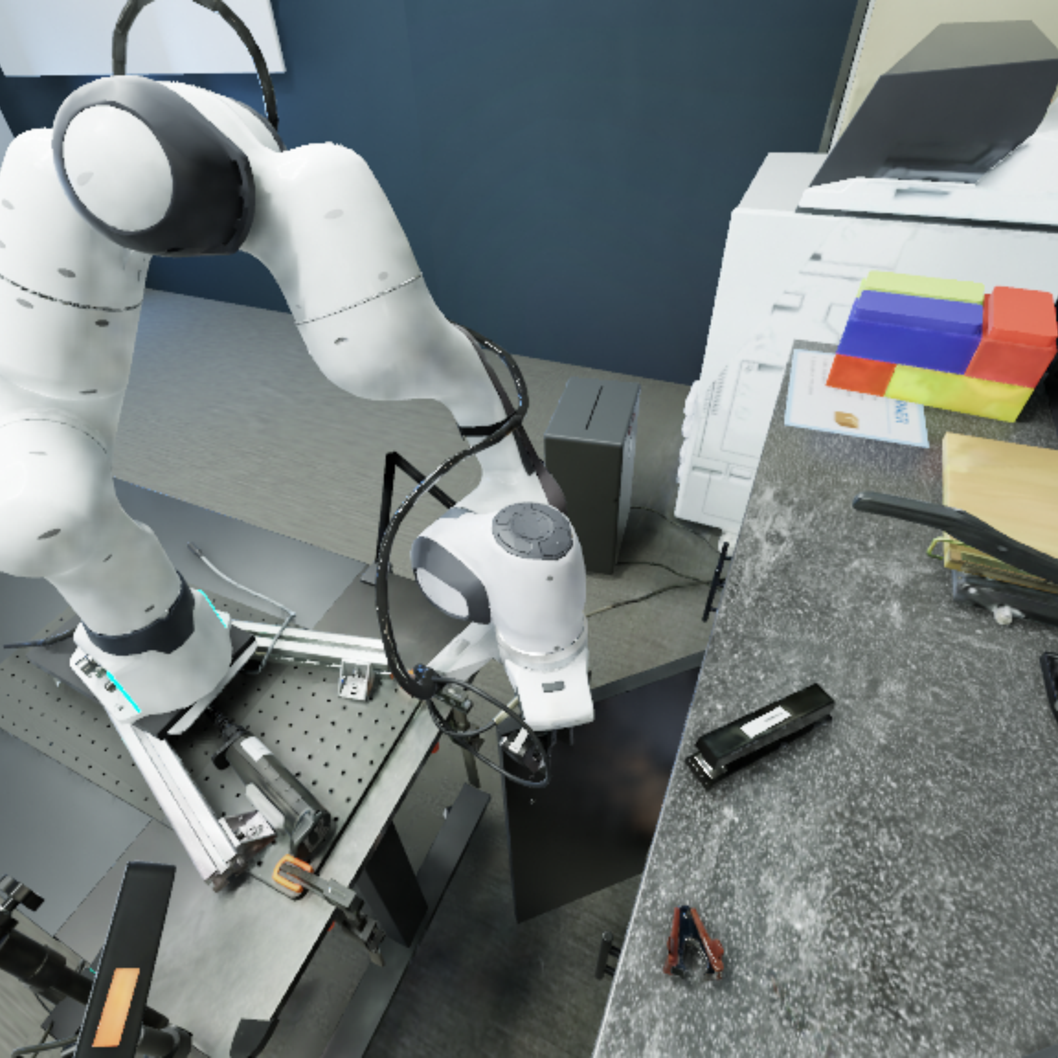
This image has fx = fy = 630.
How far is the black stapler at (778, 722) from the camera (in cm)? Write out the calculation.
Physical span ≈ 17.0 cm
Edges: (690, 771), (830, 695)
Apparent span = √((830 − 690)² + (771 − 695)²) = 159 px
Distance from the camera = focal length × physical span / apparent span = 630 × 17.0 / 159 = 67.4 cm
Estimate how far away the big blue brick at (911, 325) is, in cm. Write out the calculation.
Physical span ≈ 11.9 cm
Edges: (905, 365), (917, 295)
Apparent span = √((917 − 905)² + (365 − 295)²) = 71 px
Distance from the camera = focal length × physical span / apparent span = 630 × 11.9 / 71 = 105.6 cm
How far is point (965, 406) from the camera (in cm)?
107.0
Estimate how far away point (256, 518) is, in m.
2.349
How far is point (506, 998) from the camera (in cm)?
123.1
